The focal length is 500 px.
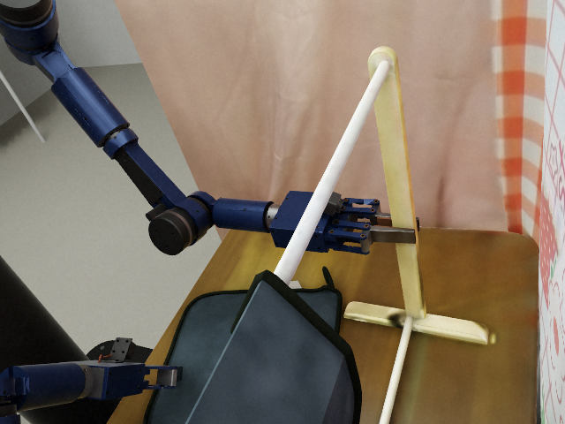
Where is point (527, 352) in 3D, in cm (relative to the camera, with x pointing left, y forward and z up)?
(-34.6, 70.1, -19.8)

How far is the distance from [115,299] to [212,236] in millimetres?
493

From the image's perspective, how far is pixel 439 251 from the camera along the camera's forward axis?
0.881m

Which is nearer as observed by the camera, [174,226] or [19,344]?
[174,226]

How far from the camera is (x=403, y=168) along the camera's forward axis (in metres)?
0.580

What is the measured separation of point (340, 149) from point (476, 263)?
0.545 metres

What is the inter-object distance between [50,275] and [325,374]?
7.631 feet

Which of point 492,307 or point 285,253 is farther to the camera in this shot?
point 492,307

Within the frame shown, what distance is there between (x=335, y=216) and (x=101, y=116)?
0.368 metres

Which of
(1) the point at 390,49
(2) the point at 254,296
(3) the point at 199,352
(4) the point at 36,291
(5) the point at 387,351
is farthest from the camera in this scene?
(4) the point at 36,291

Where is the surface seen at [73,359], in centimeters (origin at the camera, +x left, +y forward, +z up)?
(41.3, 98.0, -29.0)

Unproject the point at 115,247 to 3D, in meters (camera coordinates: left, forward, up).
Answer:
(0.798, 2.365, -0.170)

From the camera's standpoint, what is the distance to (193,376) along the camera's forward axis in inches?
31.43

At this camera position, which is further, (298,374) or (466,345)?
(466,345)

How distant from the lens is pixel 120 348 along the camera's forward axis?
712 millimetres

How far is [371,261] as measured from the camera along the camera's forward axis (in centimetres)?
90.1

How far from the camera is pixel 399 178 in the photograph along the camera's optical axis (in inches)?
23.33

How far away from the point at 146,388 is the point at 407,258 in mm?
409

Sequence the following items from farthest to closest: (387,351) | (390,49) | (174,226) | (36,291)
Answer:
(36,291) → (387,351) → (174,226) → (390,49)

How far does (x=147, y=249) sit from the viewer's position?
2.294 metres

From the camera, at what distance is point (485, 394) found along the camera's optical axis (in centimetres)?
67.0

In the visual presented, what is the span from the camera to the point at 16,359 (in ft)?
2.846

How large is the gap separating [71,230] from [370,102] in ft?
7.961
